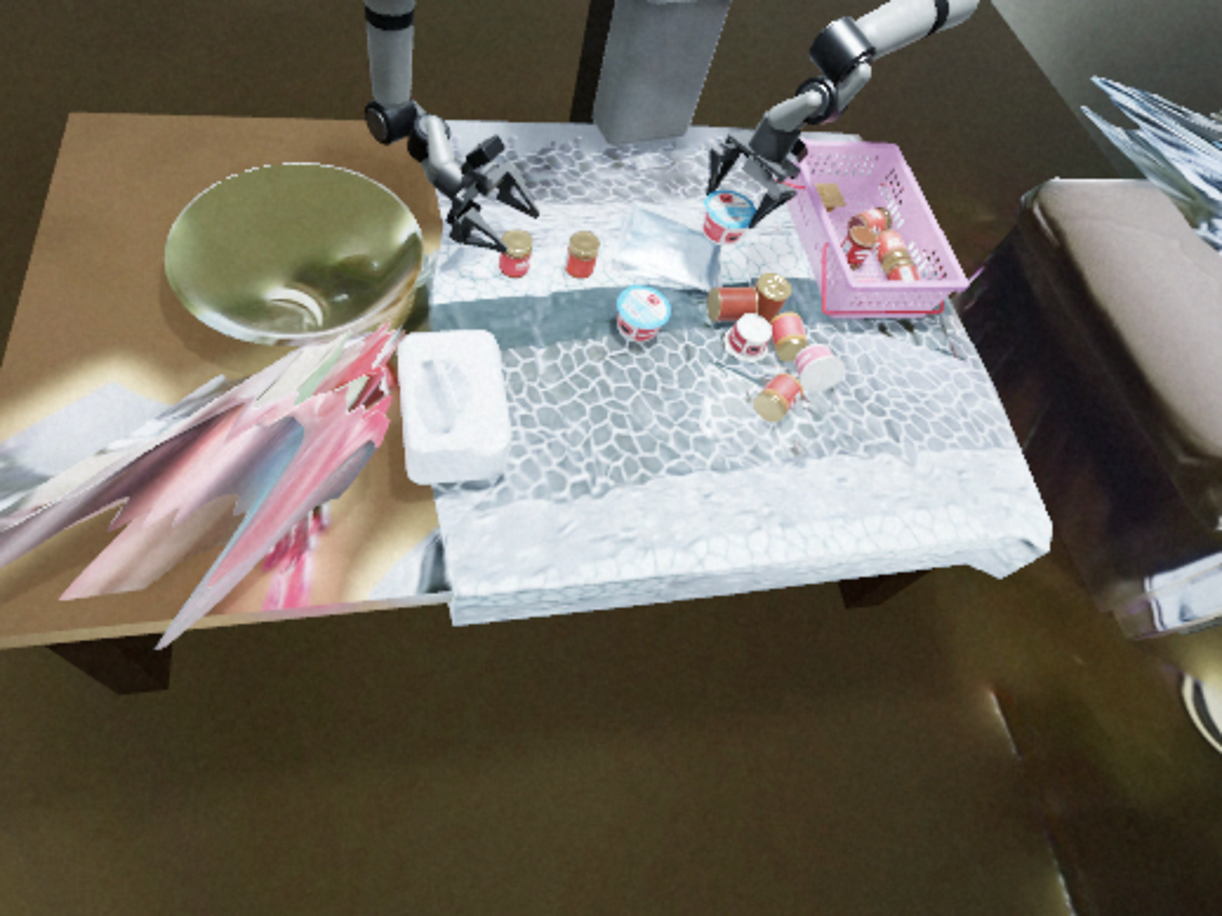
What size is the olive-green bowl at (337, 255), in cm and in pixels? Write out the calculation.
True size ≈ 34.4 cm
Edges: (165, 254), (423, 254)
Size in the image = 423 − 165 = 258 px
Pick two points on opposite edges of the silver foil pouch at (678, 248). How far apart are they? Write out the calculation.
True size ≈ 16.6 cm
Edges: (621, 228), (717, 262)
Size in the image = √((717 − 621)² + (262 − 228)²) = 102 px
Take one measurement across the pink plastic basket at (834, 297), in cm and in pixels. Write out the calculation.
True size ≈ 21.6 cm
Edges: (803, 248), (929, 206)
Size in the image = √((929 − 803)² + (248 − 206)²) = 133 px
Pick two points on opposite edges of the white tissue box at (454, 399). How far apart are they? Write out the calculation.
True size ≈ 19.3 cm
Edges: (449, 332), (460, 480)
Size in the image = √((460 − 449)² + (480 − 332)²) = 148 px
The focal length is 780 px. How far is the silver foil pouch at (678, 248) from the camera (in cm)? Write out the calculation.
Depth = focal length × true size ÷ size in the image = 780 × 16.6 ÷ 102 = 126.9 cm
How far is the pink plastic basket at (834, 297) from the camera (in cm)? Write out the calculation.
Depth = focal length × true size ÷ size in the image = 780 × 21.6 ÷ 133 = 126.7 cm
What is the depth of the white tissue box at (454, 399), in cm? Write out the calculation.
Depth = focal length × true size ÷ size in the image = 780 × 19.3 ÷ 148 = 101.7 cm
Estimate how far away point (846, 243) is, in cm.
130.6
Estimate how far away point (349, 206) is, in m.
1.195
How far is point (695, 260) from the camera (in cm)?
125.1
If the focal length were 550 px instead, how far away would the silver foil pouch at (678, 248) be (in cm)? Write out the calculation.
Depth = focal length × true size ÷ size in the image = 550 × 16.6 ÷ 102 = 89.5 cm
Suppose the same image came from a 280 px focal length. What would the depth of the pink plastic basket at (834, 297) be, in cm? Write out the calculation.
Depth = focal length × true size ÷ size in the image = 280 × 21.6 ÷ 133 = 45.5 cm
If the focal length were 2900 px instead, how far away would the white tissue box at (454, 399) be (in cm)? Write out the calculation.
Depth = focal length × true size ÷ size in the image = 2900 × 19.3 ÷ 148 = 378.2 cm
